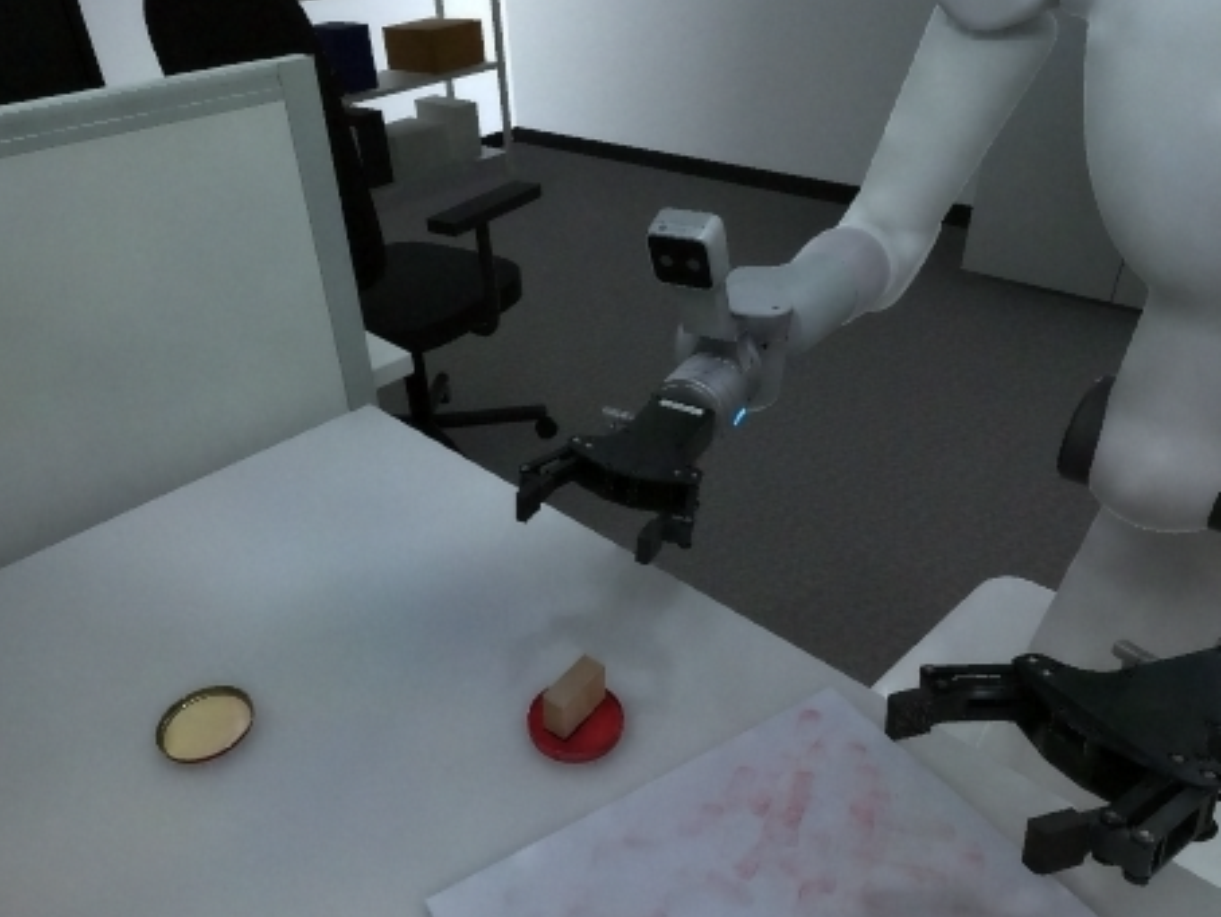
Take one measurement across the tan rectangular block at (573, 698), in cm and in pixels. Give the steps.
Physical span: about 5.6 cm
Edges: (543, 729), (604, 668)
Span in pixels = sqrt((604 - 543)^2 + (729 - 668)^2) = 86 px
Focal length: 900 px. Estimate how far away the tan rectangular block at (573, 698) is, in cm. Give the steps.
Distance from the camera = focal length * physical span / span in pixels = 900 * 5.6 / 86 = 58.6 cm
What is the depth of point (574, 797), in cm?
55.4
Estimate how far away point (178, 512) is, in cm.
85.2
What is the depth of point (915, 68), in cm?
79.3
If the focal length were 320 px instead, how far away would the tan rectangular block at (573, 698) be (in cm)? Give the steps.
Distance from the camera = focal length * physical span / span in pixels = 320 * 5.6 / 86 = 20.8 cm
